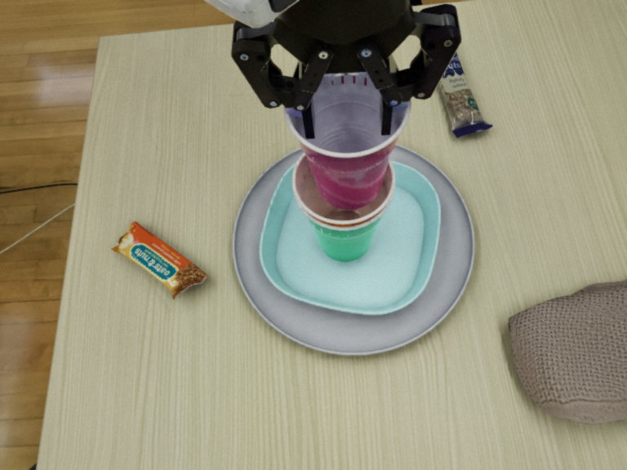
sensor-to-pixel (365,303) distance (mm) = 569
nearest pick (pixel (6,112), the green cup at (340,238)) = green cup at (340,238)
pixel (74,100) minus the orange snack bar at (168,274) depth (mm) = 1087
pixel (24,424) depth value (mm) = 1234
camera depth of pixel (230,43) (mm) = 754
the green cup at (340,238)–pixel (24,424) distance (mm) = 1082
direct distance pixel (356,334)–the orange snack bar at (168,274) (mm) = 208
